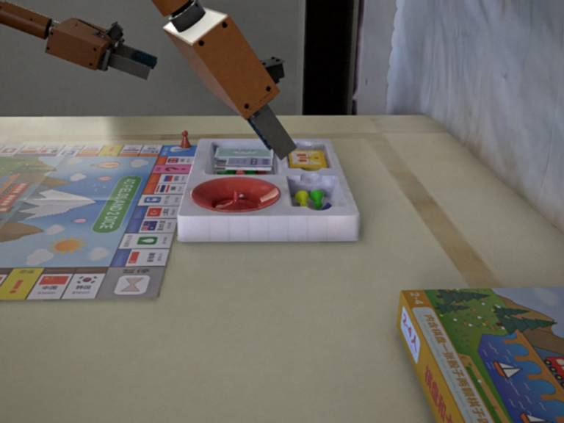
1. is the camera less than 100 cm away from the red round plastic dish near (214, 195)
Return a boolean.
True
2. is the camera less than 110 cm away from the spot at pixel (357, 170)
Return a boolean.
True
3. is the camera less than 70 cm away from the spot at pixel (203, 401)
Return a boolean.
True
4. is the camera less than 17 cm away from the spot at pixel (205, 408)
Return a boolean.
False
